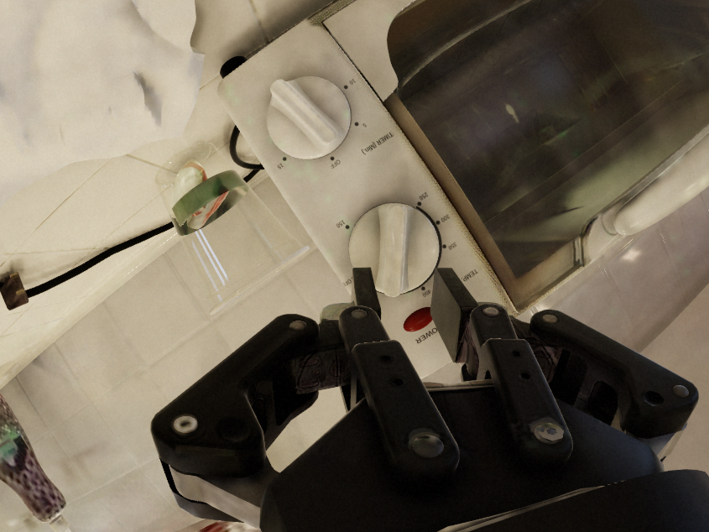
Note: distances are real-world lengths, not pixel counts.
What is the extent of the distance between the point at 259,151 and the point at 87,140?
82mm

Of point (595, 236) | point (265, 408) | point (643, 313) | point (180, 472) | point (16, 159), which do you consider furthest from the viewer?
point (643, 313)

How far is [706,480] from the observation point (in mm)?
37

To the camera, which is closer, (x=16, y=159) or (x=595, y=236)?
(x=16, y=159)

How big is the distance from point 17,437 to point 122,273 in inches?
11.48

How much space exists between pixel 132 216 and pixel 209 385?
0.994 feet

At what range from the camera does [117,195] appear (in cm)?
27.8

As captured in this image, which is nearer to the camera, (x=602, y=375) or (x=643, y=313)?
(x=602, y=375)

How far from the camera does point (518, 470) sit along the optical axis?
0.240 ft

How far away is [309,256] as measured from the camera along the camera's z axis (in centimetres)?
48.5

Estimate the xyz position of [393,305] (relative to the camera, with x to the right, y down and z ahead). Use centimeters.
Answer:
(1.8, 1.9, 20.5)

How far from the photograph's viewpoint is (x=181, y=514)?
507mm

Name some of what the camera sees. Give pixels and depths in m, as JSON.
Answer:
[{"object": "clear plastic cup", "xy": [252, 242], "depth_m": 0.282}, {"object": "power plug", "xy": [11, 286], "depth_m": 0.242}]

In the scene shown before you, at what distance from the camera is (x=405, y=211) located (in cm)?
18.2

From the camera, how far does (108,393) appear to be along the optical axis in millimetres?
493

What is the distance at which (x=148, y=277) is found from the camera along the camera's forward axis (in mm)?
483

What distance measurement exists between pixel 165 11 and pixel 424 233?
0.464 feet

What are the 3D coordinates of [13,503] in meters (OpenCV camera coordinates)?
(-0.592, 0.427, 0.506)
